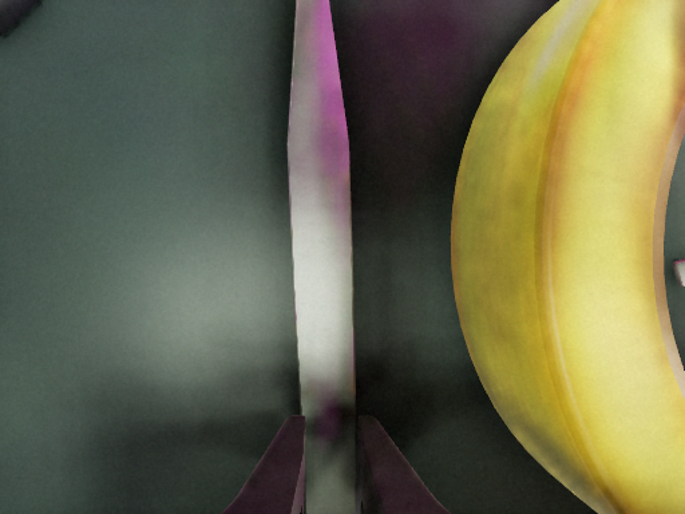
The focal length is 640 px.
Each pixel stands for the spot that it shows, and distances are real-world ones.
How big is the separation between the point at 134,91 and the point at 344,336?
0.192ft

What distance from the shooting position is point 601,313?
0.08 metres

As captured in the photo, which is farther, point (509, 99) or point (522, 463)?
point (522, 463)

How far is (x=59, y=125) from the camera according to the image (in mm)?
115

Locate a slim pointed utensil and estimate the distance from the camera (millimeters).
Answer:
[328, 212], 114 millimeters

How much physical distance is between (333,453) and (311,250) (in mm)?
38

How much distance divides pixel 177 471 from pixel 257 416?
18 mm

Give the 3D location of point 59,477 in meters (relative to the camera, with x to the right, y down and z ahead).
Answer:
(-0.053, 0.041, 0.119)

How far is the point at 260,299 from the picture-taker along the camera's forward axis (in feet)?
0.39

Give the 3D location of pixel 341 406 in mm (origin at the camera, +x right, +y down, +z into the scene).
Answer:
(0, 27, 117)

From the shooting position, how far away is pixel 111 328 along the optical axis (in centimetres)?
11.7

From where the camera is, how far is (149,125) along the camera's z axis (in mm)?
116

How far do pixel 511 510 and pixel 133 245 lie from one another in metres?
0.09

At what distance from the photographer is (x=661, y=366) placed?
0.257ft

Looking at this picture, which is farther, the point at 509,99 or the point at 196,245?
the point at 196,245

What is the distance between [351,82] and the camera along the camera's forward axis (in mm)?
117

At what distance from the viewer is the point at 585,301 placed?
3.04 inches
